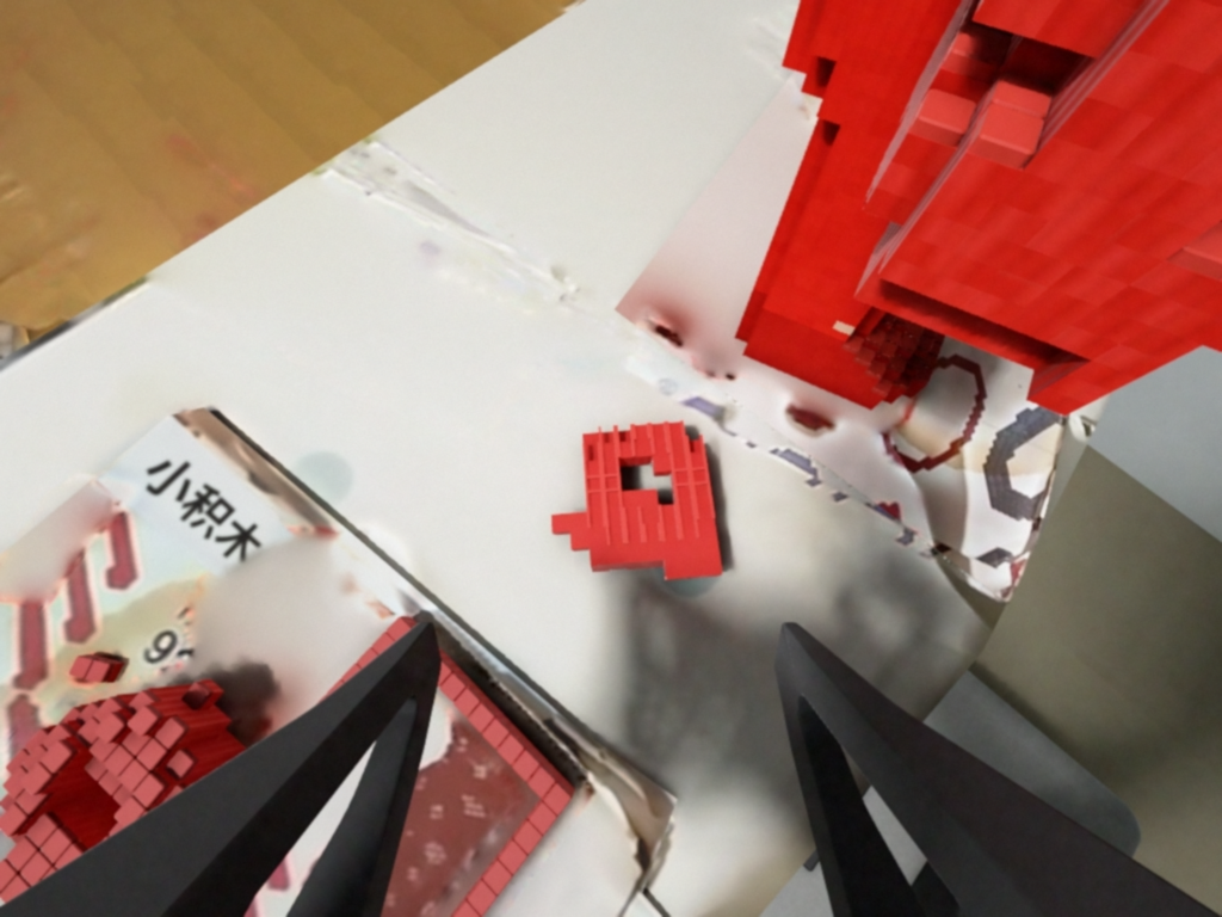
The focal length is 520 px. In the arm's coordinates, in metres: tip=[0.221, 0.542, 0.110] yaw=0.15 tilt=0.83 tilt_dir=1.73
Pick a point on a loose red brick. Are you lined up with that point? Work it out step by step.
Loose red brick: pixel (86, 668)
Going straight down, the gripper lands at: (610, 644)
Gap right in the image: about -0.192 m
Gap up in the image: about -0.008 m
Image right, in the arm's axes = (cos(yaw), sin(yaw)) = (cos(0.15), sin(0.15)) = (0.989, 0.149)
Image up, in the arm's axes = (-sin(yaw), cos(yaw)) = (-0.149, 0.989)
Move = gap right * image right + gap up * image up = -0.192 * (0.989, 0.149) + (-0.008) * (-0.149, 0.989) = (-0.189, -0.037) m
Target = tip + move = (0.221, 0.542) + (-0.189, -0.037) = (0.032, 0.505) m
Distance to move = sqrt((-0.189)^2 + (-0.037)^2) = 0.193 m
Lined up (within 0.02 m)? 0.193 >= 0.02, so no
